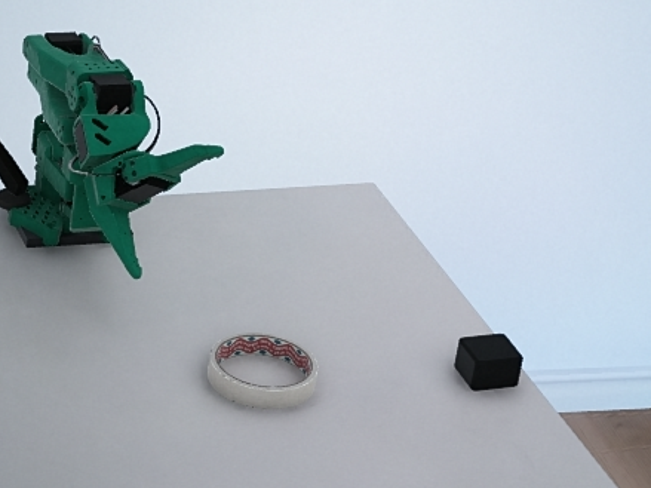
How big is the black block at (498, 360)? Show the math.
Real size ~ 6.2 cm
Edges: (454, 365), (523, 358)
Size in pixels = sqrt((523 - 454)**2 + (365 - 358)**2) = 69 px
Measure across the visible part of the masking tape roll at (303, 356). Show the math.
Real size ~ 8.9 cm
Edges: (209, 363), (315, 378)
Size in pixels = sqrt((315 - 209)**2 + (378 - 363)**2) = 107 px
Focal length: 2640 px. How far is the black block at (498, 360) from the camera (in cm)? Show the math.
Depth = focal length * real size / size in pixels = 2640 * 6.2 / 69 = 237.2 cm
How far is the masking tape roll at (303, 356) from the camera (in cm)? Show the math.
Depth = focal length * real size / size in pixels = 2640 * 8.9 / 107 = 219.6 cm
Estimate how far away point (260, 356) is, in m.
2.251
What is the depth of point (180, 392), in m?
2.184
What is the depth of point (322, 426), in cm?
216.7
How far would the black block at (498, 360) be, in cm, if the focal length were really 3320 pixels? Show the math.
Depth = focal length * real size / size in pixels = 3320 * 6.2 / 69 = 298.3 cm
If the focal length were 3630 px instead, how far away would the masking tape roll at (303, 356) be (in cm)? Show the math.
Depth = focal length * real size / size in pixels = 3630 * 8.9 / 107 = 301.9 cm
